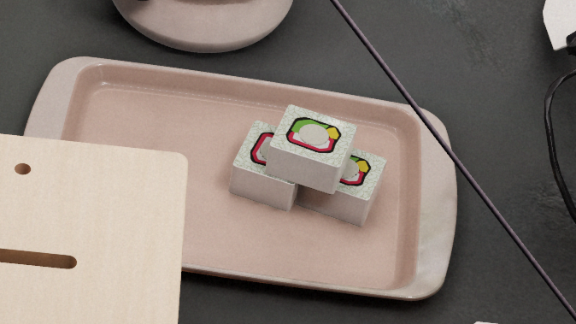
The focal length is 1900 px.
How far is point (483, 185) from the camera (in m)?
1.047
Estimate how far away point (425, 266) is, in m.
0.978
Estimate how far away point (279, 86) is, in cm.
106.4
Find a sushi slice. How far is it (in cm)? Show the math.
Location: (297, 158)
Opposite edges: (272, 137), (348, 161)
Apparent span = sqrt((348 - 272)^2 + (161 - 137)^2) = 80 px
Physical span: about 4.3 cm
Distance from the camera = focal length * physical span / apparent span = 1900 * 4.3 / 80 = 102.1 cm
